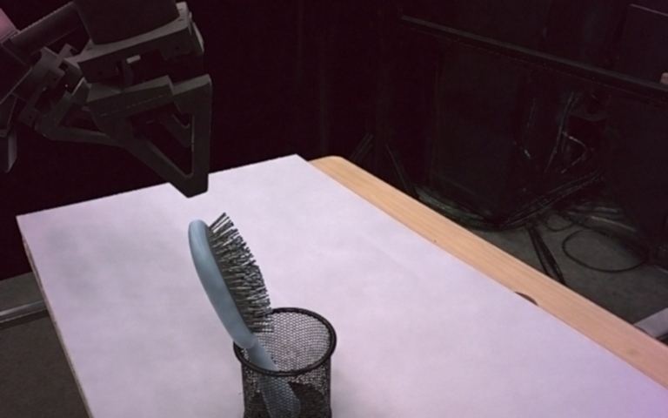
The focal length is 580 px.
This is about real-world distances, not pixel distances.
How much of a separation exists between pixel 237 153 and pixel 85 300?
124.7 centimetres

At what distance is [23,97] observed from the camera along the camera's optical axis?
57.1cm

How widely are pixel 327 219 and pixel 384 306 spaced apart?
0.779 feet

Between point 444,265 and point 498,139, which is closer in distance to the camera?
point 444,265

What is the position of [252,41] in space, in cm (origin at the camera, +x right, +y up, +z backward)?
(-25.7, 52.9, -183.3)

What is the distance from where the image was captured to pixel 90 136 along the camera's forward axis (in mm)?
587

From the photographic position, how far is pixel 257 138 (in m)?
1.964

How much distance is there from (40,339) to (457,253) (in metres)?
1.270

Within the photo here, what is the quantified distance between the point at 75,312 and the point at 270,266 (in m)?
0.247

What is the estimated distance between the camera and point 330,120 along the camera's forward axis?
2.280m

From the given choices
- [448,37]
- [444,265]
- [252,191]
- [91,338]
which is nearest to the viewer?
[91,338]

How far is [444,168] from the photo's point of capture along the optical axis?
7.430 ft

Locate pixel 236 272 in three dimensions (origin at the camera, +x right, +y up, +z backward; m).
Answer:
(-0.075, -0.049, -0.447)

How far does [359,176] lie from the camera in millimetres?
1114

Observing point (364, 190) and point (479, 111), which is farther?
point (479, 111)

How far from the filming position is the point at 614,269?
1.947 meters

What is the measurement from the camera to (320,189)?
101.1 centimetres
